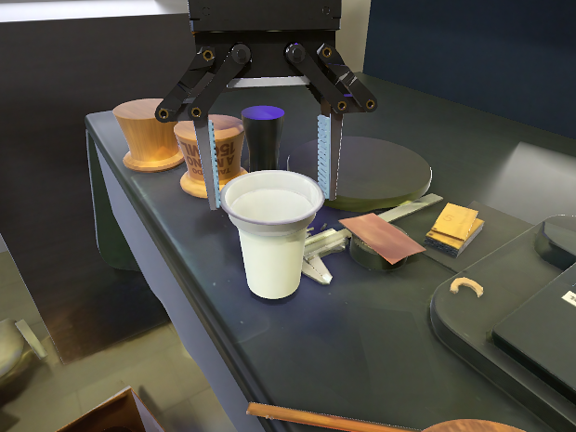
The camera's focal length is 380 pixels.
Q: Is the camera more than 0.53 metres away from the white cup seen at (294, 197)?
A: No
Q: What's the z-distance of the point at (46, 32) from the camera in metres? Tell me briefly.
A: It's about 0.738 metres away.
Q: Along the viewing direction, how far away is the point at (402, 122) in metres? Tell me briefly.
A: The camera is 0.722 metres from the point at (402, 122).
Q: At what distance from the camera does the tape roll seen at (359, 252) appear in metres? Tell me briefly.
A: Its depth is about 0.376 metres.
